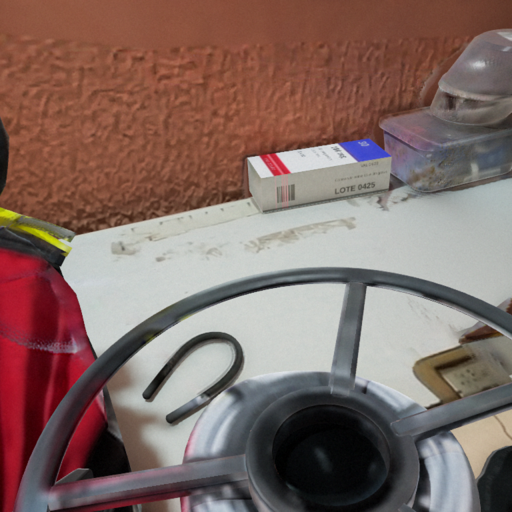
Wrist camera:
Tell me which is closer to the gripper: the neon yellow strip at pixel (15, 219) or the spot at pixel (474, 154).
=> the neon yellow strip at pixel (15, 219)
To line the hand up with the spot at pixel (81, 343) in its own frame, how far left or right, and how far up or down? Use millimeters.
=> left 83 millimetres, down 22 millimetres
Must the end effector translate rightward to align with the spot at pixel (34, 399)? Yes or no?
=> no
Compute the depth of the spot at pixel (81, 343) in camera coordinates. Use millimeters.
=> around 204 millimetres
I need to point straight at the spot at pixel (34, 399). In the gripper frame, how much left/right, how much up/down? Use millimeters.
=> left 91 millimetres, down 32 millimetres
